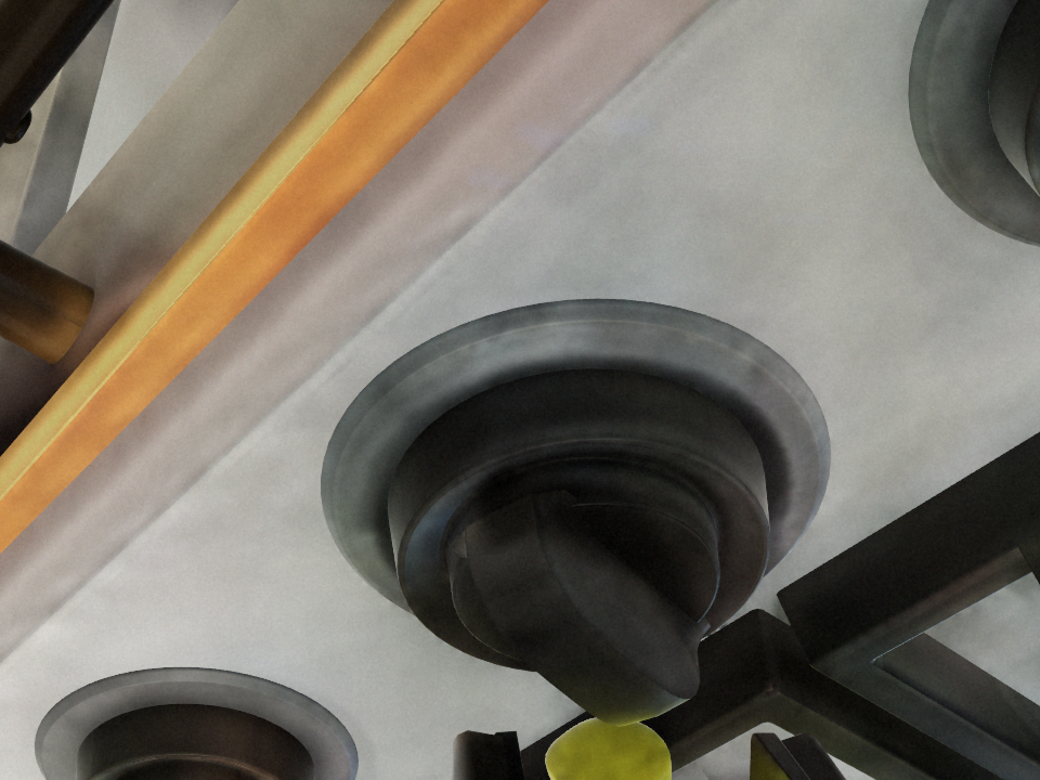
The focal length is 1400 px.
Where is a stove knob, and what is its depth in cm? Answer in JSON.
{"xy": [563, 512], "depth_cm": 14.8}
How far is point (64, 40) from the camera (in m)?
0.210
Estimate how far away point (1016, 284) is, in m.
0.147
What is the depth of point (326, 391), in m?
0.158
